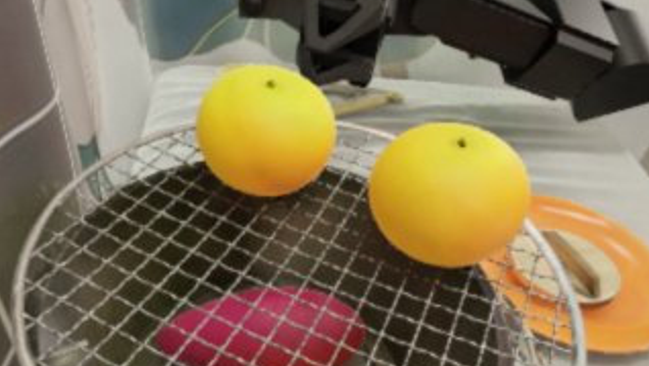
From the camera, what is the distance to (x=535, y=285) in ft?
1.600

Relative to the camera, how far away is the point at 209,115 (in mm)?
273

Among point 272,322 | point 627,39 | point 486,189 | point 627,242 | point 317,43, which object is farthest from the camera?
point 627,39

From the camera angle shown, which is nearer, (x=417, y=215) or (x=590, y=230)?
(x=417, y=215)

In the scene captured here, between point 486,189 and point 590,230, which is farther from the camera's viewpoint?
point 590,230

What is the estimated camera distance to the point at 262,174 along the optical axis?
271 mm

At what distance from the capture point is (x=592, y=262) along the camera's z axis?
0.522m

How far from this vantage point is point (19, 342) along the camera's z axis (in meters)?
0.196

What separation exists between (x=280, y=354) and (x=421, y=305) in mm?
96

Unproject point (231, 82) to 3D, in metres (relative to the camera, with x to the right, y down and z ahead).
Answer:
(-0.048, -0.050, 0.280)

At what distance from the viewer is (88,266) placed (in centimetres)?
28.0

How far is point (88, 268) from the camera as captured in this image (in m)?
0.280

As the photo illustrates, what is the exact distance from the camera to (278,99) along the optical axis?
0.895ft

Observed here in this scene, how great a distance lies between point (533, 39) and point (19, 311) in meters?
0.546

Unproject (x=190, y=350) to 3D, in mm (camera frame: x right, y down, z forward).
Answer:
(-71, 89, 278)

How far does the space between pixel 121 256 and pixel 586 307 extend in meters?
0.390

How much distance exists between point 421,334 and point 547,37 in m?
0.404

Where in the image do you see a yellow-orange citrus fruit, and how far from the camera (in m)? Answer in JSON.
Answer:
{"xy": [245, 150], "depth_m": 0.265}
